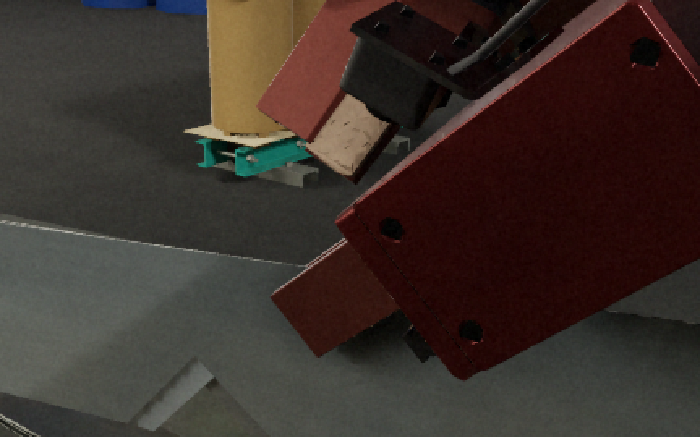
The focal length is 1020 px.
- What distance is there between the spot at <159, 298> and the spot at <376, 369>? Report lengths in m. Answer in a sentence.
- The spot at <159, 298> and the spot at <376, 369> are 0.079 m apart.
- What distance is there between the spot at <342, 127> and the spot at <409, 173>? Report lengths in m. Answer in a sentence.
- The spot at <342, 127> and the spot at <409, 173> are 0.159 m apart.
- What distance is there between the spot at <543, 140> and the spot at <316, 398>? Report lengths in m. Answer in a sentence.
- The spot at <543, 140> and the spot at <316, 398> are 0.164 m apart.
- Which is nearer to us in this shot, the spot at <198, 400> or the spot at <316, 398>? Answer in a sentence.
- Of the spot at <198, 400> and the spot at <316, 398>, the lower depth value goes to the spot at <316, 398>.
- I'm trying to tell which is farther from the camera, the spot at <159, 298> or the spot at <409, 173>. Answer in a sentence.
- Checking the spot at <159, 298> against the spot at <409, 173>, the farther from the camera turns out to be the spot at <159, 298>.
- Give me the range from the camera to the spot at <376, 369>. Report lengths in m. Answer in a sentence.
- From the viewpoint of this photo, the spot at <376, 369> is 0.306 m away.
